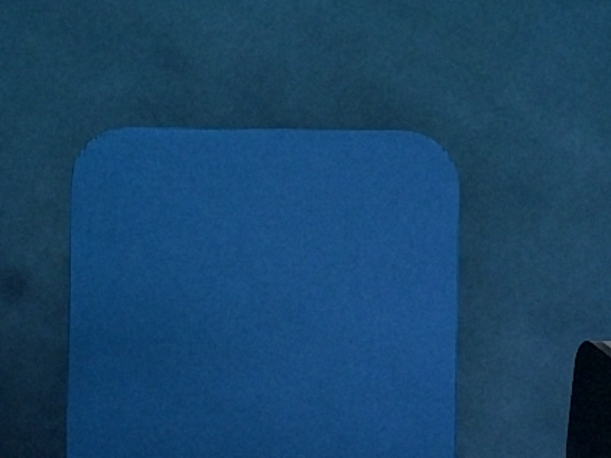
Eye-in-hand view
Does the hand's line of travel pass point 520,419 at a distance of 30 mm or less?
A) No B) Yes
A
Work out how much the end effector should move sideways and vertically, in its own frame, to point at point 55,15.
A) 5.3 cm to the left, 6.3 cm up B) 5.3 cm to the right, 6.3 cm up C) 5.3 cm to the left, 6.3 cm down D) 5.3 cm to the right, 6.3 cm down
A
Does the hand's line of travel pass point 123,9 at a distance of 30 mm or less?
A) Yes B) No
B
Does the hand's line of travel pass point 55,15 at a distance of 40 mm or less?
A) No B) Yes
A
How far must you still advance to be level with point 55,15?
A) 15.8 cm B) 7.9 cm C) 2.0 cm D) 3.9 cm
B
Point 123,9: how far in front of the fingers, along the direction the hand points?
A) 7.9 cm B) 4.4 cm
A
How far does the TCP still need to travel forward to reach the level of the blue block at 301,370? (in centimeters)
0.5 cm.
